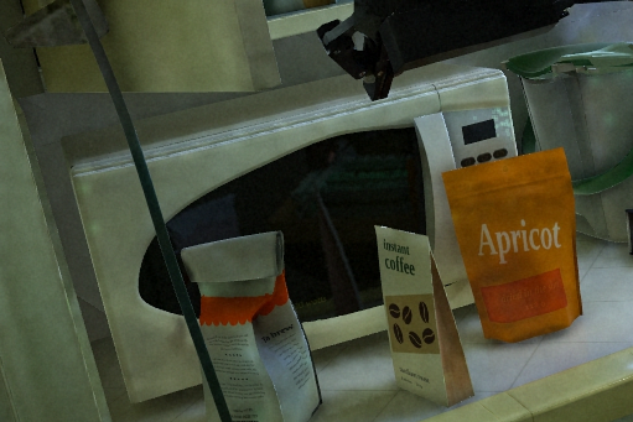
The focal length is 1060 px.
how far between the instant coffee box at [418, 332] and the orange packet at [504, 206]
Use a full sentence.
The vector from the instant coffee box at [418, 332] to the orange packet at [504, 206] has a length of 17.5 centimetres.
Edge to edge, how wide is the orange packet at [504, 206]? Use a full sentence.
The orange packet at [504, 206] has a width of 12.1 centimetres.
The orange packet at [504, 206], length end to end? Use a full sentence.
Lengthwise, the orange packet at [504, 206] comes in at around 18.0 centimetres.
